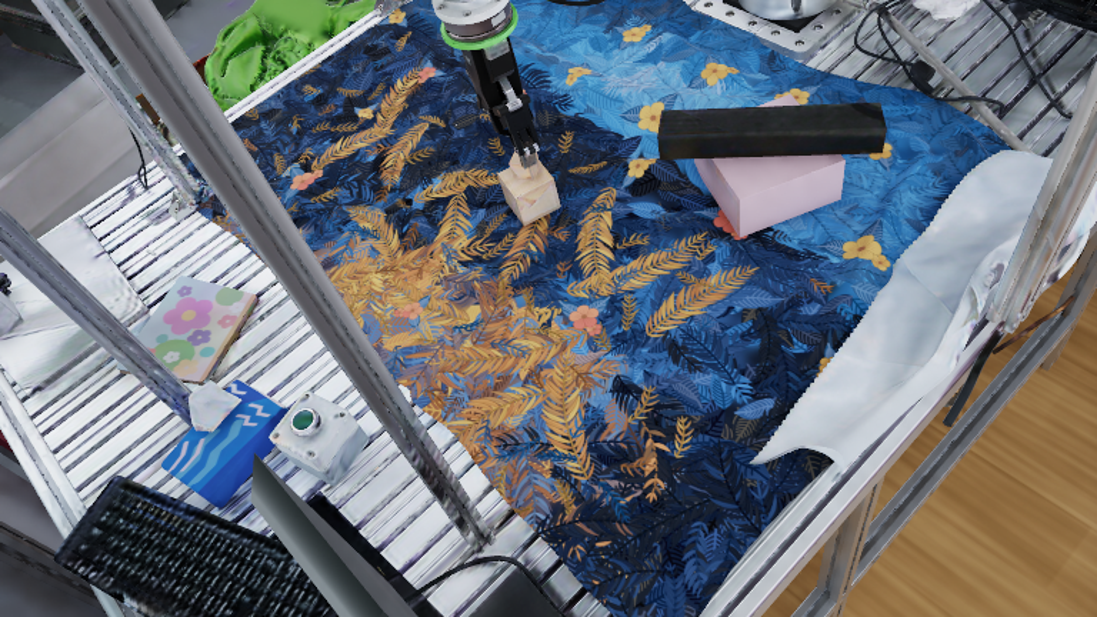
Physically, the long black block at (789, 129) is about 277 millimetres in length.
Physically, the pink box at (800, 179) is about 163 millimetres in length.
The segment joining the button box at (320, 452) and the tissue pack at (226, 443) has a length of 144 millimetres.
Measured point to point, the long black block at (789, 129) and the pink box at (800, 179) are 64 millimetres apart.
